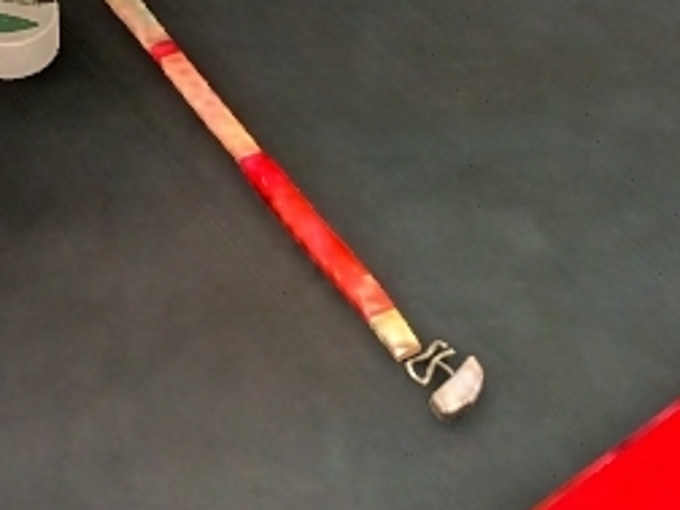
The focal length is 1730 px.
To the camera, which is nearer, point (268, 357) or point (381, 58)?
point (268, 357)

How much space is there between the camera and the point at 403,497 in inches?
17.13

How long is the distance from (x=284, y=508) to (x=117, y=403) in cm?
5.1

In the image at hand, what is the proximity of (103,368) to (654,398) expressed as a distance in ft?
0.481

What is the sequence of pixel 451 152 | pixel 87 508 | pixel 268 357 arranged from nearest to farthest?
1. pixel 87 508
2. pixel 268 357
3. pixel 451 152

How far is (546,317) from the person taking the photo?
476mm

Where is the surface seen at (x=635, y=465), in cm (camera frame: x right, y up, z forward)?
(7.5, -5.3, 43.7)

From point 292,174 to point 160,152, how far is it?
0.038 m

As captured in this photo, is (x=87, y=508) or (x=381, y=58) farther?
(x=381, y=58)

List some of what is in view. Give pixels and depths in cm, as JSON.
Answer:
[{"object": "round white bottle cap", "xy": [4, 20], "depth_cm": 49.8}]

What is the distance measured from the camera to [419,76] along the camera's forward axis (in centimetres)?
52.6

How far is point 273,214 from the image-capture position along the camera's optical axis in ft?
1.594

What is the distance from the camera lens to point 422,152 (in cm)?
50.7

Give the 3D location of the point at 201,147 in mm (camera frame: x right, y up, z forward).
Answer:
(-40, 31, 498)

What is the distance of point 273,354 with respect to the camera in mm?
457

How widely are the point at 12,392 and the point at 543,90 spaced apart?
19.1cm

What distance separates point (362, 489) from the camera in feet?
1.427

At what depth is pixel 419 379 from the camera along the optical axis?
0.454 m
